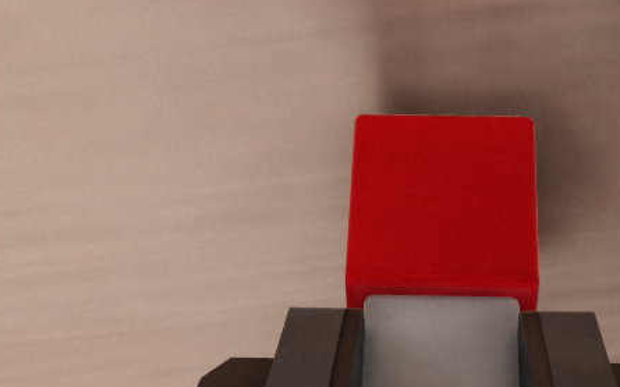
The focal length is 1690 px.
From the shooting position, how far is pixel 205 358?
0.746 feet

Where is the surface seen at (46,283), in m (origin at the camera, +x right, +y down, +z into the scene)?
(-0.033, 0.011, 0.215)

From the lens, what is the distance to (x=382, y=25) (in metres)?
0.174

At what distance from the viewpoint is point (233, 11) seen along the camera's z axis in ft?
0.571

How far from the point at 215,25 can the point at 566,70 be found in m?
0.037

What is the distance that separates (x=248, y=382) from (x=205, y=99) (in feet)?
0.154

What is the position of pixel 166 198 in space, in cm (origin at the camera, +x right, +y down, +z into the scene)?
(-1.7, 0.1, 20.0)

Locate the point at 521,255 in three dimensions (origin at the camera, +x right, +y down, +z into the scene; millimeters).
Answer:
(20, 6, 160)

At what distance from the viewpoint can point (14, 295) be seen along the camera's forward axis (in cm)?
21.8

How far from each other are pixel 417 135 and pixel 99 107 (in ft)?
0.127

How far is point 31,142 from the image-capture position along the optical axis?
193 mm

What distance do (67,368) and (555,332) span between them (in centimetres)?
10.1

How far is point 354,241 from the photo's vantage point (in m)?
0.162

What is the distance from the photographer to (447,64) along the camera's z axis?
0.586ft

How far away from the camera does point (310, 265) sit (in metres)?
0.209

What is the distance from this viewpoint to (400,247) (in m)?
0.161
